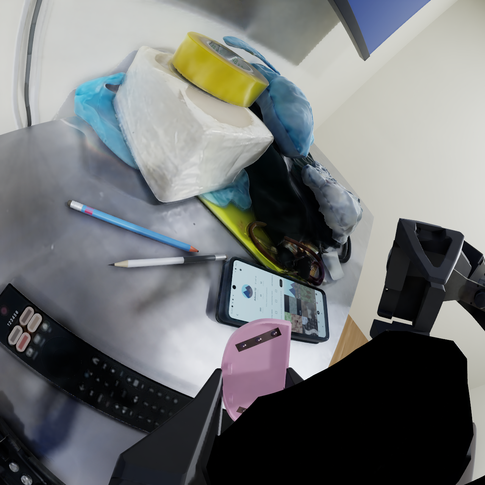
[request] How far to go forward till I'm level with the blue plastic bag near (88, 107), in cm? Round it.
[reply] 19 cm
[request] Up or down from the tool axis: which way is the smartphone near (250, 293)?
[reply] down
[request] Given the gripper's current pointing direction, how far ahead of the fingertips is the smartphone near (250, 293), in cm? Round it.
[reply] 16 cm
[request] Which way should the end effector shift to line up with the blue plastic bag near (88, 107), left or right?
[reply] left
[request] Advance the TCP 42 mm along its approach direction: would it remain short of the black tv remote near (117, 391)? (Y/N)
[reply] N
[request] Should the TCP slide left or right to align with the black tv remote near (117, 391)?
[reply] left
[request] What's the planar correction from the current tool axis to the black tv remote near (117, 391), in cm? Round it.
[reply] 10 cm left, 5 cm down
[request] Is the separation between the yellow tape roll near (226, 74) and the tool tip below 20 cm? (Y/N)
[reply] N
